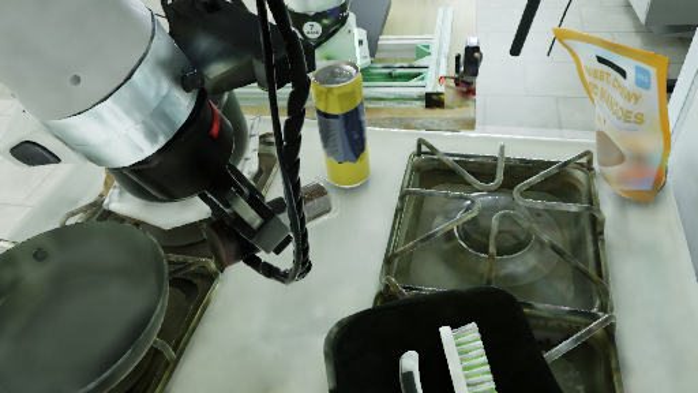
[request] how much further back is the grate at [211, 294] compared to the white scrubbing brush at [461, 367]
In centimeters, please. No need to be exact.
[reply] 17cm
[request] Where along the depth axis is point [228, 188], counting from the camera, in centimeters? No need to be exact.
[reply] 36cm
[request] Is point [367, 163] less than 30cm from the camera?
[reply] no
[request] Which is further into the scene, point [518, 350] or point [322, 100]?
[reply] point [322, 100]
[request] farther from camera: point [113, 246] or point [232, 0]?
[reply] point [232, 0]
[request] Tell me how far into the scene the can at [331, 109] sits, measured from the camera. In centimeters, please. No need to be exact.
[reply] 56cm
